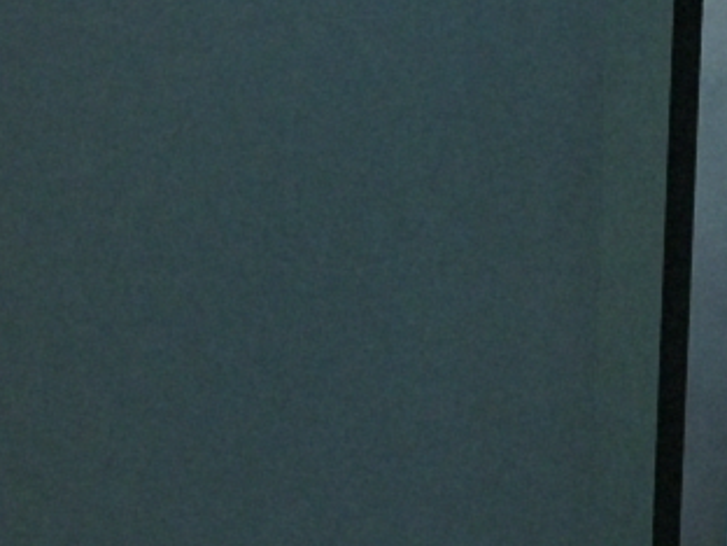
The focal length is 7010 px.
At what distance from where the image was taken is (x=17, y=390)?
4365mm

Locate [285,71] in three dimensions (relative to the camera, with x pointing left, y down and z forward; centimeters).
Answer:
(4.7, -12.2, 426.3)

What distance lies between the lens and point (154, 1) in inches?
166.18

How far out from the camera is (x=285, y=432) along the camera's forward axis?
441.3 cm

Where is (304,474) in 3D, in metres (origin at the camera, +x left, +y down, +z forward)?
(0.038, 0.127, 4.433)

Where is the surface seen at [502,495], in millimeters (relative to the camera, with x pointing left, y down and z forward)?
(-88, 142, 4465)

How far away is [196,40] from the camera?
424.1 cm

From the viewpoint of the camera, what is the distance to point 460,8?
4.256 metres

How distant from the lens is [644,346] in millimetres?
4417

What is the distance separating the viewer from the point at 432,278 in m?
4.364

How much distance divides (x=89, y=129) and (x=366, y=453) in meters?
0.310

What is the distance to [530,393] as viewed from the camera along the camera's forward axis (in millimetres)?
4424

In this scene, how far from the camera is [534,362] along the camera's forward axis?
4411 mm
